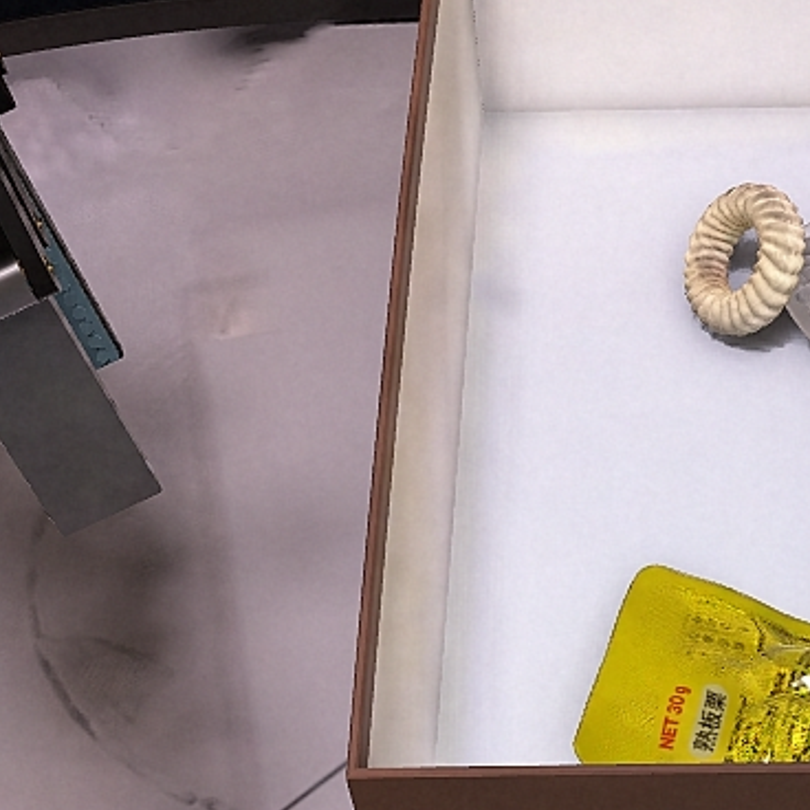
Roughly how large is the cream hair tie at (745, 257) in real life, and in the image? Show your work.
Real size ≈ 4.7 cm
Edges: (745, 182), (745, 334)
Apparent size = 334 − 182 = 152 px
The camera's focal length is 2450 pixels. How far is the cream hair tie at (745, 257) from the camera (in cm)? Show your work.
Depth = focal length × real size / apparent size = 2450 × 4.7 / 152 = 75.8 cm
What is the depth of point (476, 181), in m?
0.791
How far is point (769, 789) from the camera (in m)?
0.533
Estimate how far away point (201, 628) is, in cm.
70.4
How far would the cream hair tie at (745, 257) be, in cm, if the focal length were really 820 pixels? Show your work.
Depth = focal length × real size / apparent size = 820 × 4.7 / 152 = 25.4 cm
